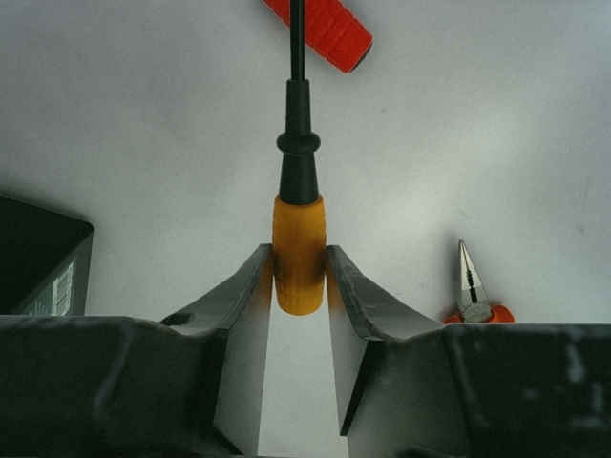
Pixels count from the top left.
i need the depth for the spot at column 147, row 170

Roughly 21.6 centimetres

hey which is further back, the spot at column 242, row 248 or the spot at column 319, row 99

The spot at column 242, row 248

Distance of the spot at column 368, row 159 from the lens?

Roughly 21.3 centimetres

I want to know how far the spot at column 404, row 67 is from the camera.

Roughly 18.9 centimetres

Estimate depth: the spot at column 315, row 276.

Roughly 14.5 centimetres

